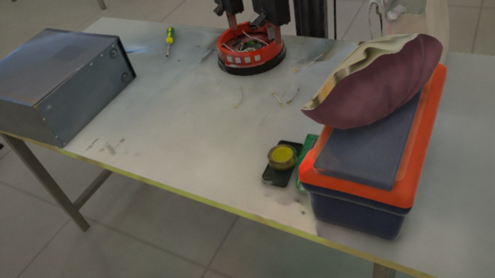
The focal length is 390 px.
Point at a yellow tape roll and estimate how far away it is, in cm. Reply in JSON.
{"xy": [279, 157], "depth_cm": 95.1}
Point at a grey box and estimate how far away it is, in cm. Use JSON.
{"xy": [55, 112], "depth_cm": 112.4}
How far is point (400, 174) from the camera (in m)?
0.676
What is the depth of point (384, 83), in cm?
70.5
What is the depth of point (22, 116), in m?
1.134
